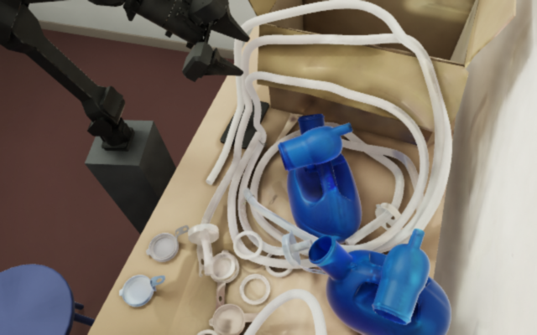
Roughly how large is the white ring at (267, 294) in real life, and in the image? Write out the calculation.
Actual size ≈ 5.8 cm
Edge pixels: (244, 300), (265, 278)
Apparent size = √((265 - 244)² + (300 - 278)²) = 30 px
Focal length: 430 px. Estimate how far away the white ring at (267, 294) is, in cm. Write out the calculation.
Depth = focal length · actual size / apparent size = 430 · 5.8 / 30 = 83.1 cm
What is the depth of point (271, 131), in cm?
106.5
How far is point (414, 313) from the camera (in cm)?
71.2
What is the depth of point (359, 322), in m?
0.741
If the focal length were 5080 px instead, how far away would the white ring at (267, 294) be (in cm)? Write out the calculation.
Depth = focal length · actual size / apparent size = 5080 · 5.8 / 30 = 982.1 cm
